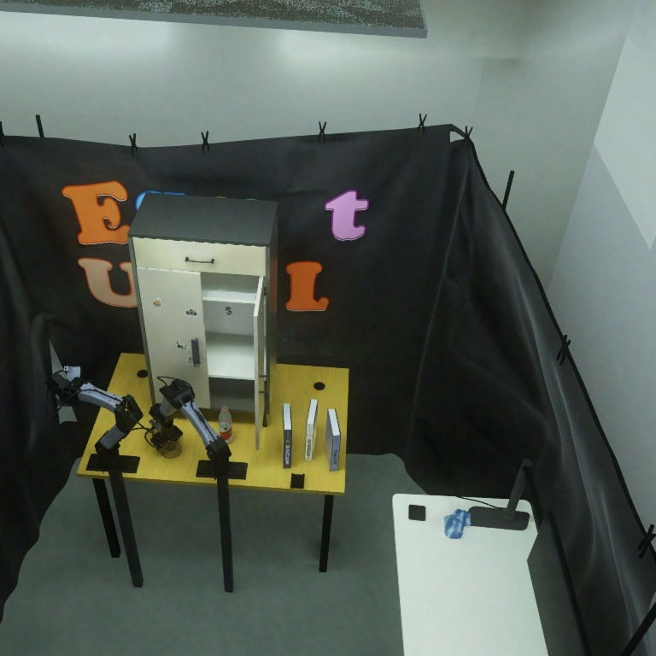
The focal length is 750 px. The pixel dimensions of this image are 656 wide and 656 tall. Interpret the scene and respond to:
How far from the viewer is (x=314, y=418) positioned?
3.442 m

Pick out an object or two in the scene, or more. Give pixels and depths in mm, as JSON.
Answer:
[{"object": "white book", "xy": [310, 429], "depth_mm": 3384}, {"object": "grey-blue book", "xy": [334, 450], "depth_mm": 3387}, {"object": "dark book", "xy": [289, 435], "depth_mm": 3331}]

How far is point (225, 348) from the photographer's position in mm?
3587

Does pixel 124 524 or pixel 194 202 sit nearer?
pixel 194 202

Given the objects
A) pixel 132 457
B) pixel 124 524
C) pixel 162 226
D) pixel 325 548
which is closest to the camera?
pixel 162 226

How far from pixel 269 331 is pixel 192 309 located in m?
0.338

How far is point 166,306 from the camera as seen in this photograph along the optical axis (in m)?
3.160

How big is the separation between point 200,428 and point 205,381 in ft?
1.208

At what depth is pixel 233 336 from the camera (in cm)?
365.6

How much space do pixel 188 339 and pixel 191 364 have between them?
14.9 centimetres

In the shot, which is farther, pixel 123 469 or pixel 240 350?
pixel 240 350

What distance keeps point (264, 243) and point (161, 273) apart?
0.456 m

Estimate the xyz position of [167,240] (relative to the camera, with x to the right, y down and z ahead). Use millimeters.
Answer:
(-628, -343, 2952)

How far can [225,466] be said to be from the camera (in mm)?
3149

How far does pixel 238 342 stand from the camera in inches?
142.54

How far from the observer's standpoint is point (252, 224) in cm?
303.3

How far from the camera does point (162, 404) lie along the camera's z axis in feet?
10.753

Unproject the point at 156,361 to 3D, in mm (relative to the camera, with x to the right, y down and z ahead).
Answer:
(-769, 152, 3381)
